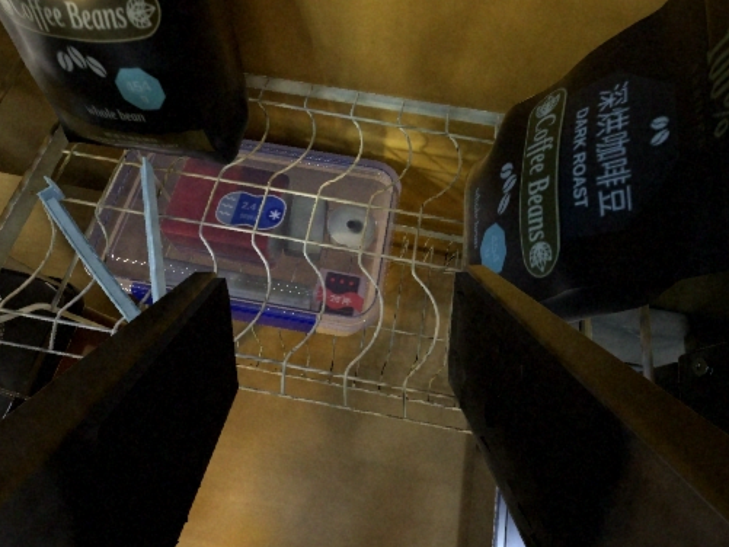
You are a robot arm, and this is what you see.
Tell me the distance between pixel x=691, y=480 and the light blue bag clip at x=96, y=268.
0.296 metres.

The light blue bag clip at x=96, y=268 is how far from the camera?
0.255 metres.

Of pixel x=386, y=442 and pixel x=691, y=480, which lies nearer to the camera?
Pixel x=691, y=480.

What depth would a depth sensor at the camera report for pixel x=640, y=197?
0.152 metres.

Between pixel x=274, y=28 and pixel x=114, y=64, which is further from where the shot was taken?
Pixel x=274, y=28.

How far into the scene is pixel x=665, y=490, counting from the camera?
0.031 metres.

Depth to pixel x=175, y=332, please.
0.053 metres.

For the log: distance between pixel x=175, y=332 and pixel x=274, y=28?
0.305 metres.

